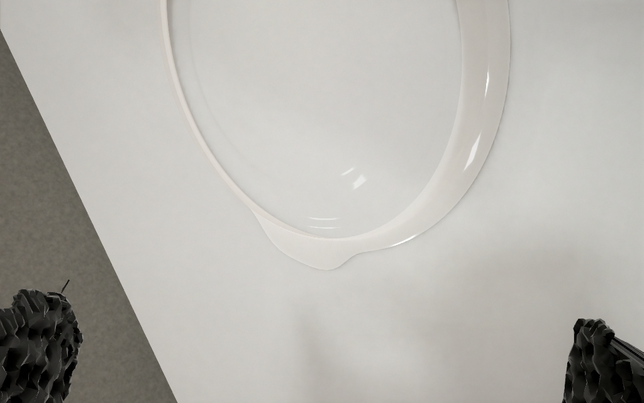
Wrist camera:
point (39, 237) along-axis offset from the jaw tips = 19.6 cm
end effector advance needed to reach point (10, 117) = 23.3 cm
point (39, 237) left/right of gripper = Left
side offset from the jaws to point (10, 117) = 20.0 cm left
point (46, 234) left-right relation to gripper = Left
point (46, 234) distance from lens = 33.4 cm
